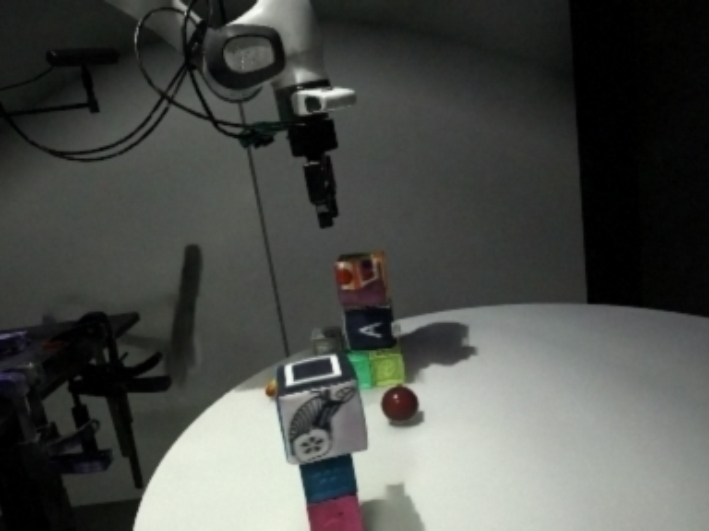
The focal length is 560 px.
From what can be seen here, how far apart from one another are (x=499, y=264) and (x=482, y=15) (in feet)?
2.411

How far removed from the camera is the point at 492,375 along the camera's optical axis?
922 mm

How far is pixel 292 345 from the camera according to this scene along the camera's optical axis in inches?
72.82

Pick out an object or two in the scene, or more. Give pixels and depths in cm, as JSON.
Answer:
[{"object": "dark red plum", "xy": [394, 408], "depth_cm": 79.6}, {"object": "toy cube block", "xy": [368, 283], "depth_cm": 91.3}, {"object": "light green building block", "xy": [390, 375], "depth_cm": 93.6}]

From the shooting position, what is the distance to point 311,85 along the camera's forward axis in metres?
0.831

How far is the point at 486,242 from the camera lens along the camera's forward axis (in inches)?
69.30

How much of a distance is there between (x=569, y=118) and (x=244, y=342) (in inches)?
48.15

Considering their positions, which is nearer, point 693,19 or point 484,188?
point 693,19

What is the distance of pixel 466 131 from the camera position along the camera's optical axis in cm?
168.3

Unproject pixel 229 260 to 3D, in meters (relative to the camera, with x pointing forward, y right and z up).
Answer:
(1.786, -0.396, 0.014)

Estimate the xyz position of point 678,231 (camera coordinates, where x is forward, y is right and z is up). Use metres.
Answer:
(1.501, 0.858, 0.090)

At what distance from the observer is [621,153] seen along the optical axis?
5.564 ft

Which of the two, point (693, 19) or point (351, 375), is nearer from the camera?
point (351, 375)

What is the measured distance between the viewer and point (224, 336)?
1846mm

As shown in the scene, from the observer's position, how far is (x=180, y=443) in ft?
2.798

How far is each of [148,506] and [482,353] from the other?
59.5 centimetres

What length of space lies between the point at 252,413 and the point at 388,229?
953mm

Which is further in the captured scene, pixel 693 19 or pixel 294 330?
pixel 294 330
